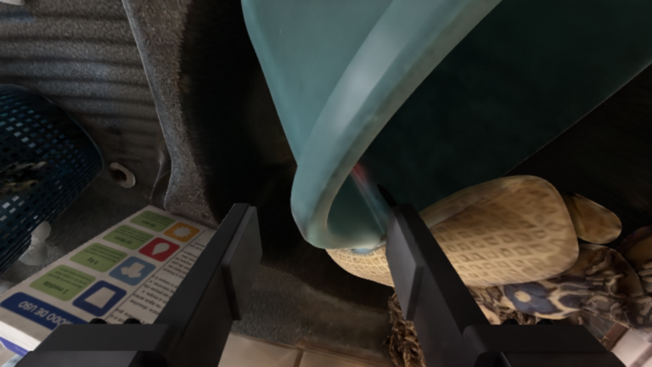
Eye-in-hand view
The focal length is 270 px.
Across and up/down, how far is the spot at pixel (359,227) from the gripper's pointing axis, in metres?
Right: 0.028 metres and down: 0.053 metres.
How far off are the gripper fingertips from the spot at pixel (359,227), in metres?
About 0.099 metres.
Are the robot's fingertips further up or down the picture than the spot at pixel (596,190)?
Down.
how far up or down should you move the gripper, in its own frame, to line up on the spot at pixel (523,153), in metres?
Down: 0.034 metres.
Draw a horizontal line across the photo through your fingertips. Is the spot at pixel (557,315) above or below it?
Below.
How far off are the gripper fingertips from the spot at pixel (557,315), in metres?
About 0.239 metres.
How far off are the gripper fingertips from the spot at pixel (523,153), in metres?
About 0.313 metres.
